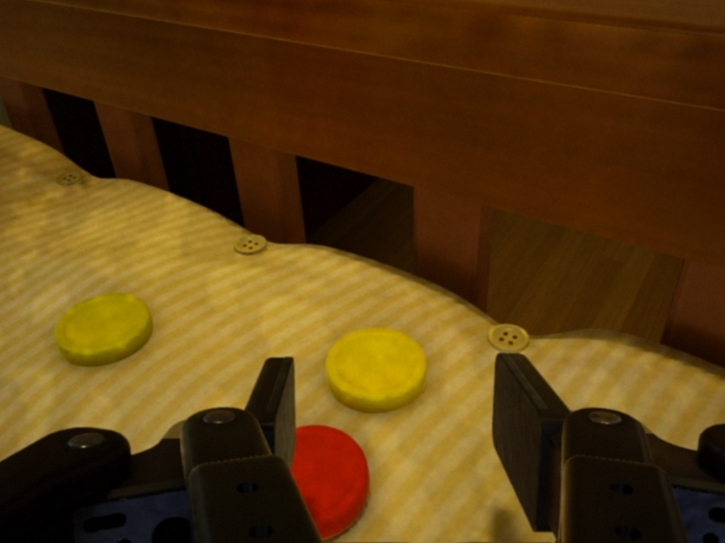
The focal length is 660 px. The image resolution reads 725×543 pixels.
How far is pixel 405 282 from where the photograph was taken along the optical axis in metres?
0.25

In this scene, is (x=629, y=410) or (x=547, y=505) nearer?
(x=547, y=505)

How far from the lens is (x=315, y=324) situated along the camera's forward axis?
0.23 meters

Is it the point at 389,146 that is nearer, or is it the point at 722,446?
the point at 722,446

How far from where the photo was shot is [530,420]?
0.384 feet

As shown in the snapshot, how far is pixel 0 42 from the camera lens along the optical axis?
37.3 centimetres

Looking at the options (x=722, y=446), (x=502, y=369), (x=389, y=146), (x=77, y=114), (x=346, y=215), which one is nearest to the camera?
(x=722, y=446)

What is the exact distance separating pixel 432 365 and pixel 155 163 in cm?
22.6

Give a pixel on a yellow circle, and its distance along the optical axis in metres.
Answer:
(388, 370), 0.206 metres

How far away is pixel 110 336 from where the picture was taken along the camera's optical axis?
0.22 meters

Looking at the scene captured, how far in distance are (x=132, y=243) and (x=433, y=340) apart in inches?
5.33

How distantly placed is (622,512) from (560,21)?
140 mm

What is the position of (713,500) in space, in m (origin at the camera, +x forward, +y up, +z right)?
(0.093, -0.032, 0.049)

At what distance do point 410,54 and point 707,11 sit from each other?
7.9cm

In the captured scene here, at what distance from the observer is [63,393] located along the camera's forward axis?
209 mm

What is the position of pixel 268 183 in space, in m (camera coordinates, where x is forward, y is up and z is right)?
(0.311, 0.041, -0.044)

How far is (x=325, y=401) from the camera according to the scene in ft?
0.67

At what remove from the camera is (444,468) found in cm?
18.3
